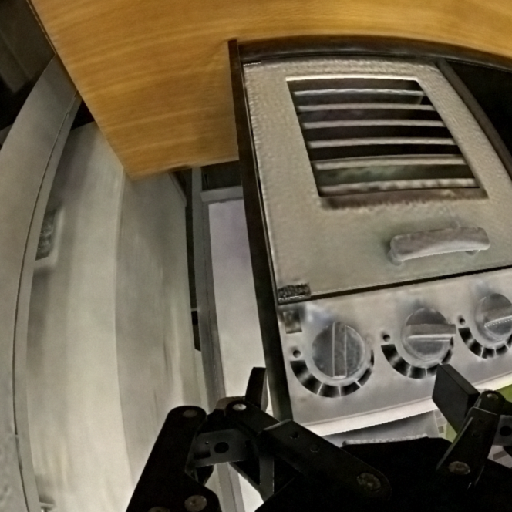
<question>wrist camera vertical offset from the gripper's centerline to the hob knob @ <436, 333></question>
<answer>up by 0.7 centimetres</answer>
<question>Determine, in the wrist camera frame, whether the TCP must shift up or down to point straight at the oven door @ <369, 170>.</question>
<answer>up</answer>
<question>From fingertips to the spot at pixel <384, 73>, what's the distance?</question>
<answer>39.7 centimetres</answer>
<question>How much lateral travel brings the tool tip in line with the oven door @ <369, 170>?</question>
<answer>right by 4.4 centimetres</answer>
<question>How far is the spot at pixel <398, 65> from the end of the gripper fingers?</question>
<answer>43.1 centimetres</answer>
<question>how far left-right is the hob knob @ <436, 333> relative to the hand</question>
<answer>right by 7.3 centimetres</answer>
